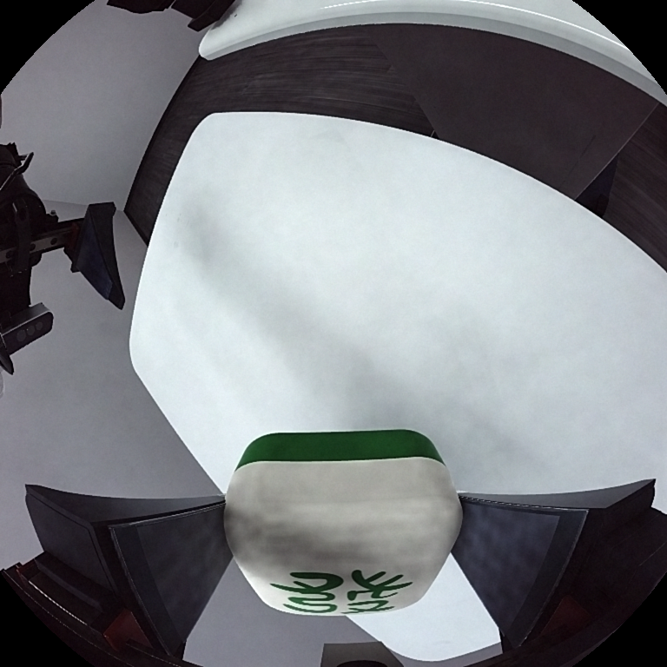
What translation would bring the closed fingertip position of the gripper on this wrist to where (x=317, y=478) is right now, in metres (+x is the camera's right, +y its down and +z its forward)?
(-0.008, -0.025, -0.018)

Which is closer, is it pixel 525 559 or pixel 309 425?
pixel 525 559

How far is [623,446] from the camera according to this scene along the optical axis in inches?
4.05

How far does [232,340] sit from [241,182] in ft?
0.554

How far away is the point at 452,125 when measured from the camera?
392 mm

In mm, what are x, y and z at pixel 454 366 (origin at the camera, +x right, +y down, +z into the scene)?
(77, 21, 167)

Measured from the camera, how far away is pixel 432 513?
68mm

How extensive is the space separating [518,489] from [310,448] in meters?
0.155

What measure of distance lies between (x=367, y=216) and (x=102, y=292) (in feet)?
0.649

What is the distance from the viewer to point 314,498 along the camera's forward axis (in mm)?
74

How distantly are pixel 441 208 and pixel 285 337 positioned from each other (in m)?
0.159

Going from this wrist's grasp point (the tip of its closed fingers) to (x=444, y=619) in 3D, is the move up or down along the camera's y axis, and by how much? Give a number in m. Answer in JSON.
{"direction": "down", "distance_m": 0.214}

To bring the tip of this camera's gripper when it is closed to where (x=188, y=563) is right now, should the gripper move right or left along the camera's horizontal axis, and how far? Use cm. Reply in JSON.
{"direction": "left", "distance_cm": 4.1}

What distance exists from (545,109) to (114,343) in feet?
4.247

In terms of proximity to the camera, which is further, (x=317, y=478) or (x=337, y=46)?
(x=337, y=46)

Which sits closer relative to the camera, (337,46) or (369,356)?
(369,356)

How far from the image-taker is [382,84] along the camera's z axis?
0.813 meters

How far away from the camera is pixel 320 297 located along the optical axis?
217 millimetres

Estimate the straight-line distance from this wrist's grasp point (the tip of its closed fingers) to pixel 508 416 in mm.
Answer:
119

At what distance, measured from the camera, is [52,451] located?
0.396 metres

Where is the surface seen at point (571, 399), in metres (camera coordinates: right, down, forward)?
(0.146, 0.041, 0.126)

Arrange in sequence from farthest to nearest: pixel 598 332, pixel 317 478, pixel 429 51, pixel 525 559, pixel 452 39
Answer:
1. pixel 429 51
2. pixel 452 39
3. pixel 598 332
4. pixel 317 478
5. pixel 525 559

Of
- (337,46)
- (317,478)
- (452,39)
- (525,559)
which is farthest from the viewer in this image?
(337,46)

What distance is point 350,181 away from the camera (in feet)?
0.649

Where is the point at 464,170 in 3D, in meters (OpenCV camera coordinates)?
(0.088, -0.109, 0.154)

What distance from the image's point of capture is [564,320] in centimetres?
12.9

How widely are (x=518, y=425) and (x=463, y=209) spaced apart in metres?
0.142
